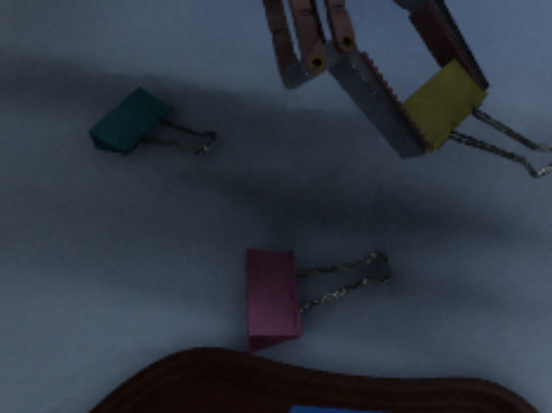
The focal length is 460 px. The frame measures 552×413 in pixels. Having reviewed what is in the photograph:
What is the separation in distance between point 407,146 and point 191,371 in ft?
0.51

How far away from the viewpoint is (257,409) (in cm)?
25.1

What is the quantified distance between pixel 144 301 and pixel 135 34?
291 millimetres

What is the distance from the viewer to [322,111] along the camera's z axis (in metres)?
0.37

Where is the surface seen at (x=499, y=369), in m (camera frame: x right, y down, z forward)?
(0.114, 0.084, 0.226)

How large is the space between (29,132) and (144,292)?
0.624ft

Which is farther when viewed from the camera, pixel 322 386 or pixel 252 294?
pixel 252 294

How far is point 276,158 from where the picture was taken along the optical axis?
351 millimetres

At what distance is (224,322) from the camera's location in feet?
0.95

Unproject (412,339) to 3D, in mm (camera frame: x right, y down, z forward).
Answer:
(75, 70, 249)

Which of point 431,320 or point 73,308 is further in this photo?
point 73,308

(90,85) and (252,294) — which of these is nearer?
(252,294)

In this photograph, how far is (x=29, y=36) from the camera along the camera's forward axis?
20.61 inches

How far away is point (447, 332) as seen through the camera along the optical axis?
24.5cm

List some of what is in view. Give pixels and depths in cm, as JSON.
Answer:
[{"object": "pink binder clip", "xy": [278, 287], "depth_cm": 27.9}, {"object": "teal binder clip", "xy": [120, 123], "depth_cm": 38.9}, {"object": "yellow binder clip", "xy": [452, 109], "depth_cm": 22.3}]

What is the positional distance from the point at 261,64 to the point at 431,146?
0.798 feet

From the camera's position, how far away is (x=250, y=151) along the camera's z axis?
362mm

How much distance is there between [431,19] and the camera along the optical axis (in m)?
0.22
